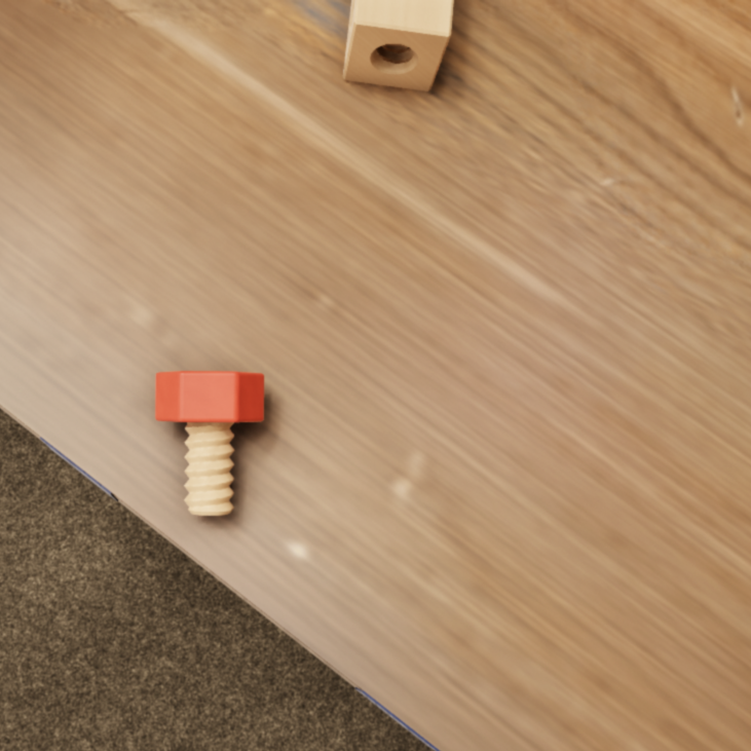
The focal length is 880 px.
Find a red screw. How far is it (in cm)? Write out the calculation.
Pixel: (209, 456)
Edge pixels: (209, 371), (209, 515)
Apparent size = 515 - 371 = 144 px
Actual size ≈ 3.6 cm
Depth = focal length × actual size / apparent size = 880 × 3.6 / 144 = 22.0 cm
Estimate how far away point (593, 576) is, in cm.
22.8
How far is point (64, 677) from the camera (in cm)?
92.1
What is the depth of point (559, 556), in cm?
22.8
